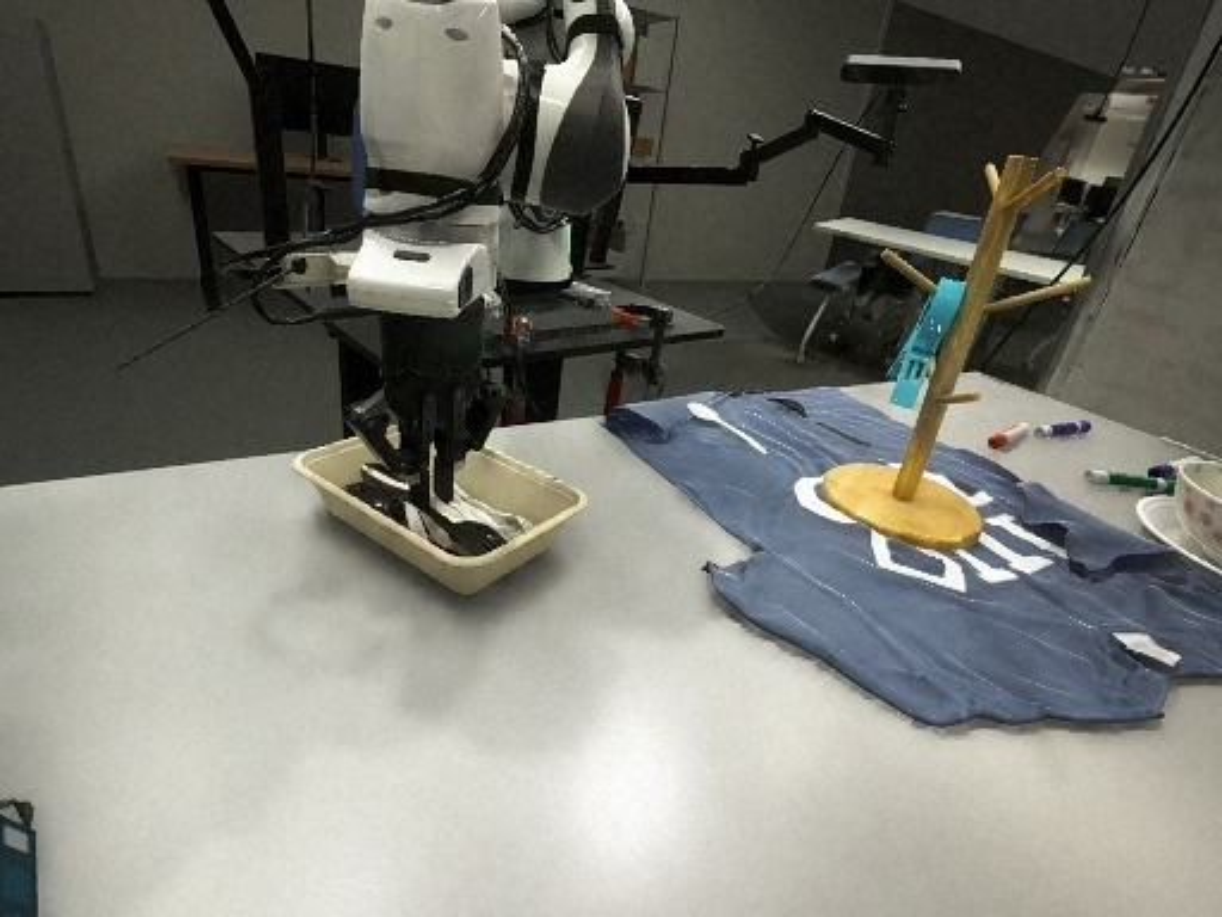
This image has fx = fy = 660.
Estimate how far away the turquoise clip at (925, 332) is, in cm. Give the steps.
True span ≈ 12.1 cm
Edges: (894, 403), (950, 279)
Span in the image = √((950 − 894)² + (403 − 279)²) = 136 px
Distance from the camera = focal length × true span / span in the image = 660 × 12.1 / 136 = 58.7 cm
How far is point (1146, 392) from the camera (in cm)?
152.1
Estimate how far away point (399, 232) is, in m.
0.410
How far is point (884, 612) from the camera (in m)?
0.541
